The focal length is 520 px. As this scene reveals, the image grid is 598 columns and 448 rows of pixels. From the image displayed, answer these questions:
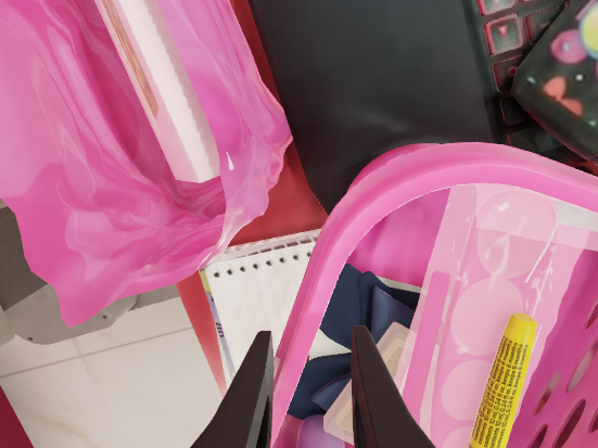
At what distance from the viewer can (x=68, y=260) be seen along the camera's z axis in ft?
0.652

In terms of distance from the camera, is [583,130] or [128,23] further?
[583,130]

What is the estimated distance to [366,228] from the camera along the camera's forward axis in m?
0.142

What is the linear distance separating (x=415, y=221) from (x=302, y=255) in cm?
6.5

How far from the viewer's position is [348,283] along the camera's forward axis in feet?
0.915

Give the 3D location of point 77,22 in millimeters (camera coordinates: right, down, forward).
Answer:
(-116, -106, 280)

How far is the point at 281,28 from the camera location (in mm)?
260

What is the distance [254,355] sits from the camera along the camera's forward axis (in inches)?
4.65

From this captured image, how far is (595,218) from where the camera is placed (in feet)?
0.662

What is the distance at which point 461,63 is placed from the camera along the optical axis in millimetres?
253

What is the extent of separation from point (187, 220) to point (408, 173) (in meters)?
0.172

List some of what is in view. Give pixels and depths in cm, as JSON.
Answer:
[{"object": "yellow tube", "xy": [503, 368], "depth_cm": 24.0}]

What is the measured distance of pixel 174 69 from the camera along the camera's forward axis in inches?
6.78

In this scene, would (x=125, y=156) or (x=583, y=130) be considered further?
(x=125, y=156)

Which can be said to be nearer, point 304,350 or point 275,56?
point 304,350

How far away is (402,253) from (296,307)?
12.8 cm

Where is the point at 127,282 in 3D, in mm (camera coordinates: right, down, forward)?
(-64, 22, 196)

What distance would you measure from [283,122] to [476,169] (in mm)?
148
